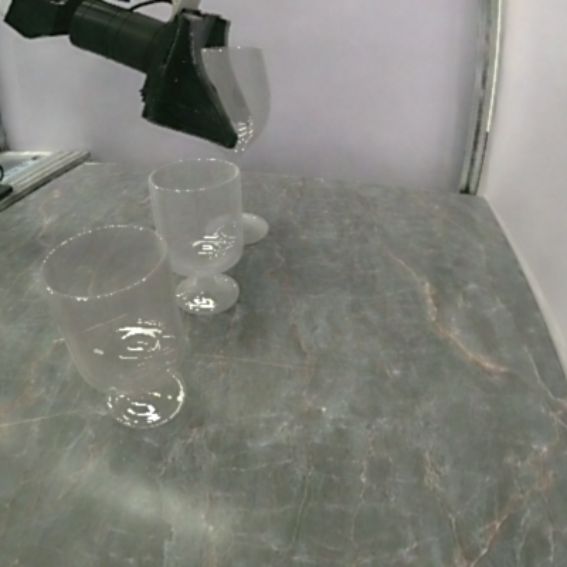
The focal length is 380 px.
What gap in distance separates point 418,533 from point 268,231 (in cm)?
33.4

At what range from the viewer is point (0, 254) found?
37.3 cm

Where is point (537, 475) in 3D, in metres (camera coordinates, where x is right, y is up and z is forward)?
(0.161, -0.127, 0.188)

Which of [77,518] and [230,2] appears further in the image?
[230,2]

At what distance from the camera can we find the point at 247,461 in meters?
0.211

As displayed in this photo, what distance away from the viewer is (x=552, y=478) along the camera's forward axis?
184mm

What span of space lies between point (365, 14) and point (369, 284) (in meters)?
0.402

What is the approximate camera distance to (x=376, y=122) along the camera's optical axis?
551 mm

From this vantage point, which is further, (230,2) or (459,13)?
(230,2)

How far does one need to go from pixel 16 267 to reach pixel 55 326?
5.18 inches

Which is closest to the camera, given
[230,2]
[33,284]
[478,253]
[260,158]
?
[33,284]

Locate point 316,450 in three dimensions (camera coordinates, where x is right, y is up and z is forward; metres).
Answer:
(0.021, -0.101, 0.218)

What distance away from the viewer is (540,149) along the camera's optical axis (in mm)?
351

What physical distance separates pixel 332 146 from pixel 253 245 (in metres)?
0.285

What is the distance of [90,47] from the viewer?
0.946 ft

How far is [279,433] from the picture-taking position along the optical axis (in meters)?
0.228

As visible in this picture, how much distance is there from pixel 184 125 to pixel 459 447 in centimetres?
33.2

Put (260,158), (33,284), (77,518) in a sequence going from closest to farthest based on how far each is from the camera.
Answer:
(77,518) < (33,284) < (260,158)

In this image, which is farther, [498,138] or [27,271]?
[498,138]

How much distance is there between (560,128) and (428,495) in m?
0.357

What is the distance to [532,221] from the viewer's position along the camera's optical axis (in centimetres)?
38.0

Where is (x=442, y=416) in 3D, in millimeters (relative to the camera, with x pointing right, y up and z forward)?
(107, -91, 234)

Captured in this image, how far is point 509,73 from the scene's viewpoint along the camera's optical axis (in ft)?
1.366
